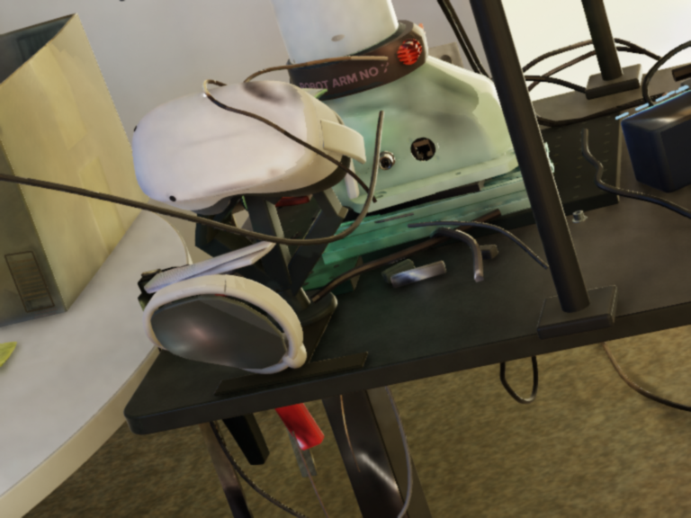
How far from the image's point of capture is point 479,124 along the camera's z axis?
151.2 centimetres

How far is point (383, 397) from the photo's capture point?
1.719 metres

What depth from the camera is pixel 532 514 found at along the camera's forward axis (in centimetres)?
252.7

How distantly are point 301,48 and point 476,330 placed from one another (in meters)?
0.352

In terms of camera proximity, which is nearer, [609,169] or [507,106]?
[507,106]

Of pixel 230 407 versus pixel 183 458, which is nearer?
pixel 230 407

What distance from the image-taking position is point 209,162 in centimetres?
132.0

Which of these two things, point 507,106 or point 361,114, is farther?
point 361,114

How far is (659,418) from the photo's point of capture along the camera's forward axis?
268.2cm

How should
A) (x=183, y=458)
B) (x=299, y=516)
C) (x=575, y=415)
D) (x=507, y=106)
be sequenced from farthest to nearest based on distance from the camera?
(x=183, y=458), (x=575, y=415), (x=299, y=516), (x=507, y=106)

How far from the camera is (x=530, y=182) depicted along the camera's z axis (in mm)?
1236

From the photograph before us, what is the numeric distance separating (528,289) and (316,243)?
0.760 ft

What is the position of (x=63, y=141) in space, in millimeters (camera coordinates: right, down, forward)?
(-333, -139, 1921)

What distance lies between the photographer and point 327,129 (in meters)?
1.341

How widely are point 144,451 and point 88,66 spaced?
128.7cm

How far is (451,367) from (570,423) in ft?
4.881

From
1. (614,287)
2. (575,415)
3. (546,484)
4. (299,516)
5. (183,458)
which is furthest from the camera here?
(183,458)

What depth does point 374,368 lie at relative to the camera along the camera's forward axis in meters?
1.328

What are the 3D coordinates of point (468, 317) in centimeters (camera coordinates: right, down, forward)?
(10.3, 4.8, 135.9)

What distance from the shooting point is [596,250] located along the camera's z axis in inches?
55.18

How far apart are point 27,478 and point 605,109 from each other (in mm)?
724

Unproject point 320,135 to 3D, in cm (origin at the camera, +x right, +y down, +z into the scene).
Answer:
(-2.0, -10.1, 132.6)

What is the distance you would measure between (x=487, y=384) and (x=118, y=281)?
49.05 inches
